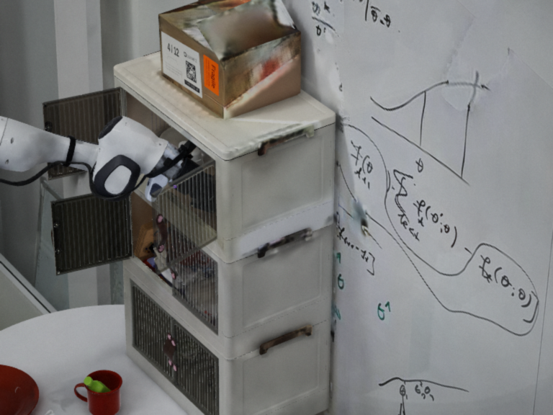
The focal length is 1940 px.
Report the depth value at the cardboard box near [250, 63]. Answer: approx. 4.2 m
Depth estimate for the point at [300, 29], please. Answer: approx. 4.3 m
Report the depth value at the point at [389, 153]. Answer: approx. 4.2 m
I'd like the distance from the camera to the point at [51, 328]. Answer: approx. 5.0 m
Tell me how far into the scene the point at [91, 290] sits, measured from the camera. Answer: approx. 5.4 m
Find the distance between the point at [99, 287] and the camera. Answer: approx. 5.3 m
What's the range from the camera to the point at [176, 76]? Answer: approx. 4.4 m
